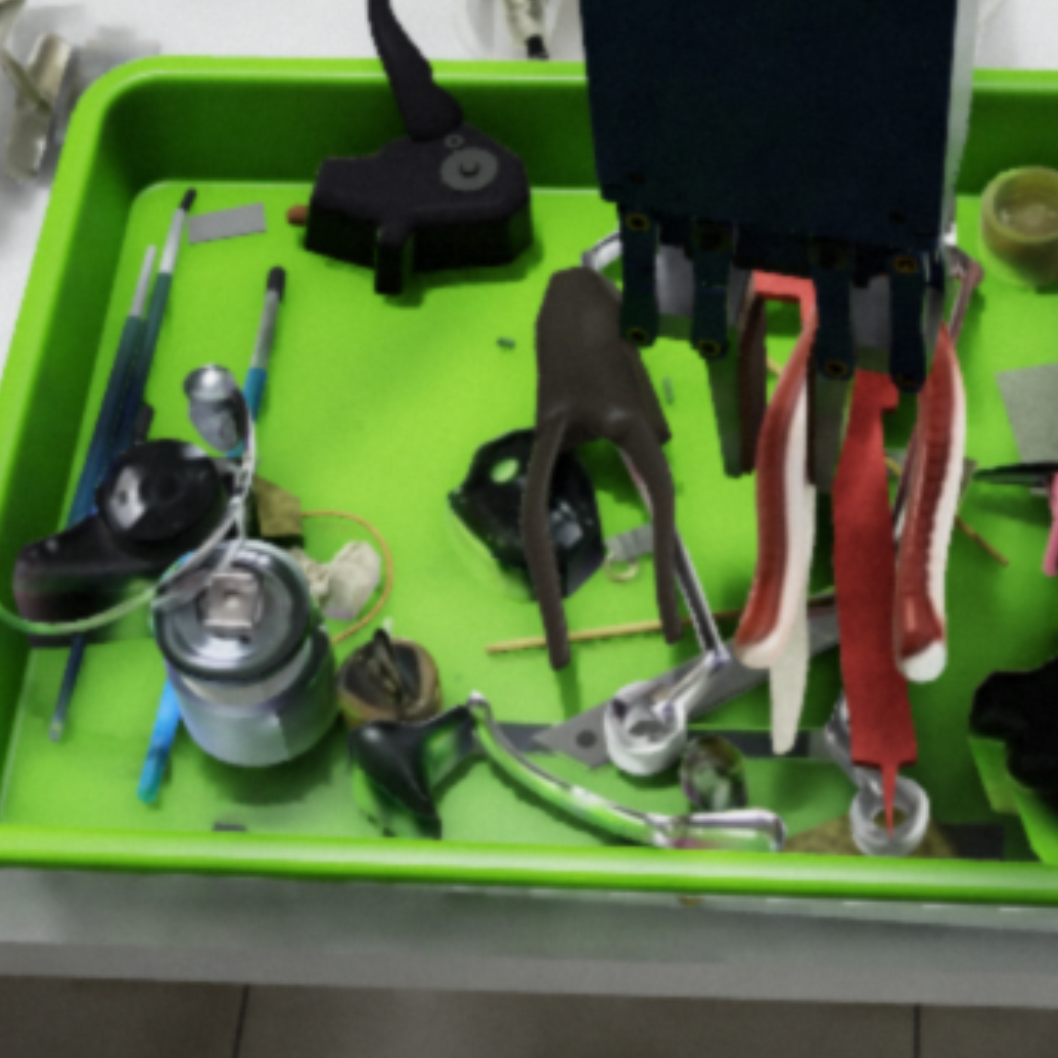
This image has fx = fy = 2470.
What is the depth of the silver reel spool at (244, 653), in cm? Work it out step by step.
True size ≈ 4.6 cm
Edge pixels: (168, 681), (327, 624)
Size in pixels = √((327 - 168)² + (681 - 624)²) = 169 px
Depth = focal length × true size / size in pixels = 2470 × 4.6 / 169 = 67.2 cm
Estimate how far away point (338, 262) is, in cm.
79.0
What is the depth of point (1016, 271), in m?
0.770
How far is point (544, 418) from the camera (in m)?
0.723
